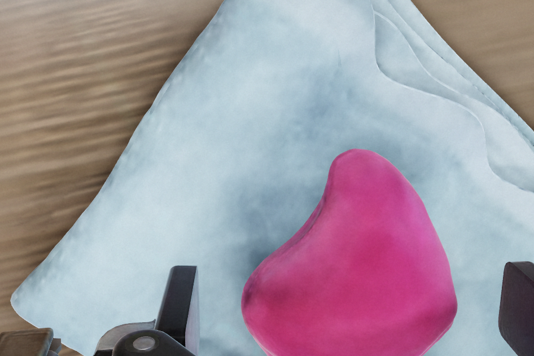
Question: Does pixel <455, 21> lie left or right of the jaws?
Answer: Right

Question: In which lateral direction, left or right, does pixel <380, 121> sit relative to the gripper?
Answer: Right

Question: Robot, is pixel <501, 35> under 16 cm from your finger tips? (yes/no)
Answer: Yes

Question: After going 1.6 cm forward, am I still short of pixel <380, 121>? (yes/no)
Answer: Yes

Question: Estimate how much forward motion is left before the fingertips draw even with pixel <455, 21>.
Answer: Approximately 4.9 cm

